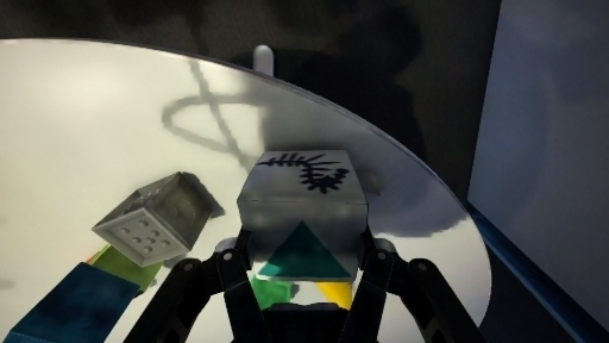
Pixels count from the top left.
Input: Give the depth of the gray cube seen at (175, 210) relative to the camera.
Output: 18.3 cm or so.
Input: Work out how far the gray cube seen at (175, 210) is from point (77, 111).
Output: Just about 11.1 cm.
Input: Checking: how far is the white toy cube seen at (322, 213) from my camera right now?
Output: It's 12.1 cm away.
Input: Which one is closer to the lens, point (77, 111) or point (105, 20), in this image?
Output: Going with point (77, 111).
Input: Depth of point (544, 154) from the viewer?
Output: I'd estimate 68.3 cm.
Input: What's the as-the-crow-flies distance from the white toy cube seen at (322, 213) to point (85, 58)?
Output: It's about 20.3 cm.
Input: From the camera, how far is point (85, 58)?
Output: The depth is 15.2 cm.
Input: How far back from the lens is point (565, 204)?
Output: Estimated at 65.3 cm.
